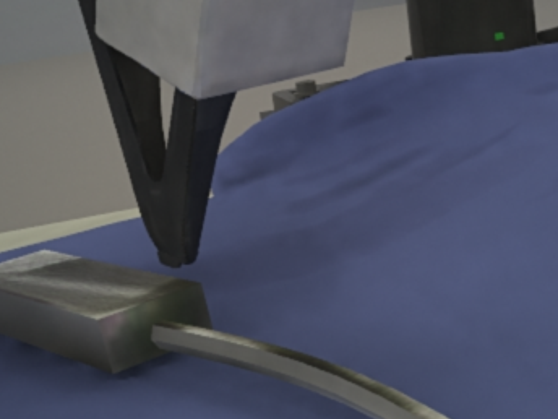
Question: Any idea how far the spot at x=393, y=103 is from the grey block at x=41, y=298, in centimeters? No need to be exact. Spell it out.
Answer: Eighteen centimetres

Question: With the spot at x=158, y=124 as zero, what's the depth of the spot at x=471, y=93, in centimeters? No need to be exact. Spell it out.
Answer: Eleven centimetres

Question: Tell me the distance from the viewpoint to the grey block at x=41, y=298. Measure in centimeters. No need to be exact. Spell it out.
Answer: Twenty-six centimetres

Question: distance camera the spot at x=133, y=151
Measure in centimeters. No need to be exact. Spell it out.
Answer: Twenty-nine centimetres

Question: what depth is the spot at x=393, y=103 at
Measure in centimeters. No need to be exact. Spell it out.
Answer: Forty-one centimetres

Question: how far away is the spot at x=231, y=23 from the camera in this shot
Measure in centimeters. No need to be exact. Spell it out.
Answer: Seventeen centimetres

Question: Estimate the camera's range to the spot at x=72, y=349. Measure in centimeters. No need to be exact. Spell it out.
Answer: Twenty-five centimetres

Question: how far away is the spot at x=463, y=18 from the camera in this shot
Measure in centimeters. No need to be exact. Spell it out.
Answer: Fifty-six centimetres

